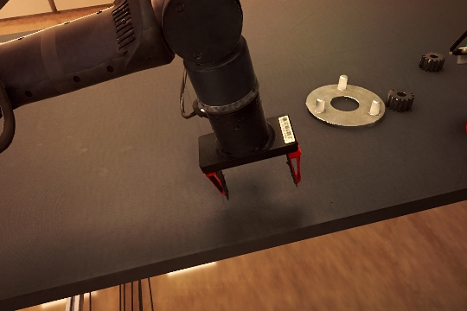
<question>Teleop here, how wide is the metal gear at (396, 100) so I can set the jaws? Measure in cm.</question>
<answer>4.5 centimeters</answer>
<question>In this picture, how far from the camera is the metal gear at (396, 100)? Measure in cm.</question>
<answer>60.3 centimeters</answer>
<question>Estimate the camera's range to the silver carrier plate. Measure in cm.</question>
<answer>61.0 centimeters</answer>
